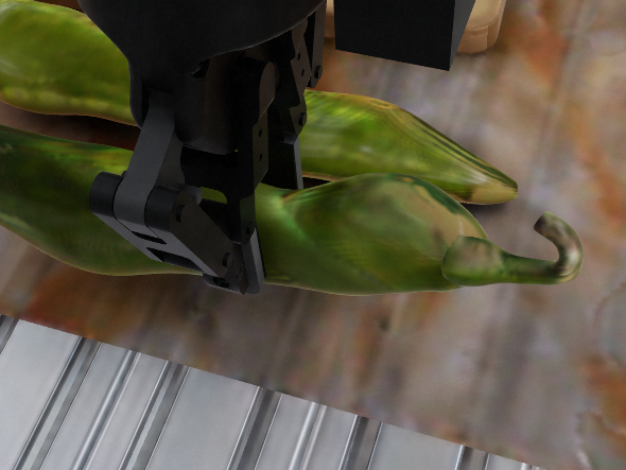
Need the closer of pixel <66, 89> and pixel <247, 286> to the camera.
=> From the camera's viewpoint, the closer of pixel <66, 89> and pixel <247, 286> is pixel <247, 286>.
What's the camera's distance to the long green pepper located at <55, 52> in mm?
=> From the look of it, the long green pepper located at <55, 52> is 426 mm from the camera.
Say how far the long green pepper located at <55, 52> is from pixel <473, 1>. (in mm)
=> The real-world distance between the long green pepper located at <55, 52> and pixel <473, 1> is approximately 269 mm.
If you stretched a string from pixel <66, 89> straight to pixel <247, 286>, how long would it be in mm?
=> Measured in 3D, the distance from pixel <66, 89> to pixel <247, 286> is 147 mm.
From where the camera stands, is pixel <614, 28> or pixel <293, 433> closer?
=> Of pixel <614, 28> and pixel <293, 433>, the camera is closer to pixel <293, 433>.
